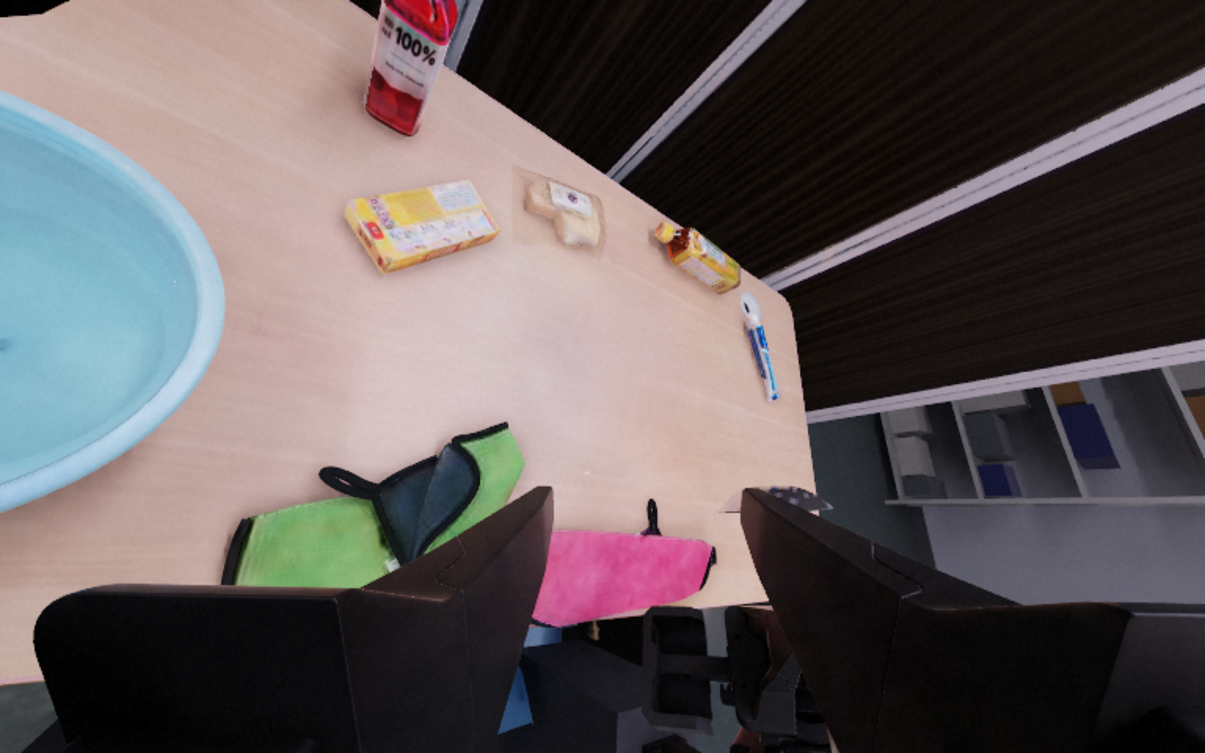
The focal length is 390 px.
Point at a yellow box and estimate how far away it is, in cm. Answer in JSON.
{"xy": [411, 228], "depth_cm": 43.0}
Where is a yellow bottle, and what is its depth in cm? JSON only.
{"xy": [724, 278], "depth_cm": 77.7}
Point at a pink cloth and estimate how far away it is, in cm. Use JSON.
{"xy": [612, 571], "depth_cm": 48.0}
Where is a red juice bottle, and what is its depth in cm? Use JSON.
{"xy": [394, 77], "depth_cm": 41.6}
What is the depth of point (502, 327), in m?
0.501
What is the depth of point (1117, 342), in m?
0.914
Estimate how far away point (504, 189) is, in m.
0.559
